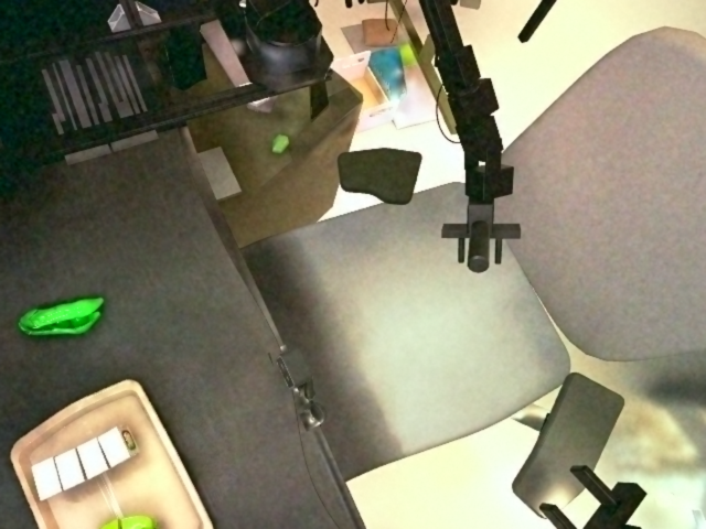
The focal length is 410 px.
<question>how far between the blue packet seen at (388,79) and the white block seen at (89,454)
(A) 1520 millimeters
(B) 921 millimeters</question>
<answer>A</answer>
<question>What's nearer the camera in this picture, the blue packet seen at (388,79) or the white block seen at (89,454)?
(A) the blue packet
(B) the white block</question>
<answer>B</answer>
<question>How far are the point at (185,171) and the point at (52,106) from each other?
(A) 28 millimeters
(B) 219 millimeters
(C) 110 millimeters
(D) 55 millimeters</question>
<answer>B</answer>
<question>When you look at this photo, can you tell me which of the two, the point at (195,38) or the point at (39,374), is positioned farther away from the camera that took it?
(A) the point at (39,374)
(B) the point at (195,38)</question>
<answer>B</answer>
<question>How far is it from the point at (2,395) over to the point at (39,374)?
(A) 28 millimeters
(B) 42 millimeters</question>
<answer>B</answer>
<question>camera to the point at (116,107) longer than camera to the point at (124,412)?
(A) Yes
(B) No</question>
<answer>A</answer>
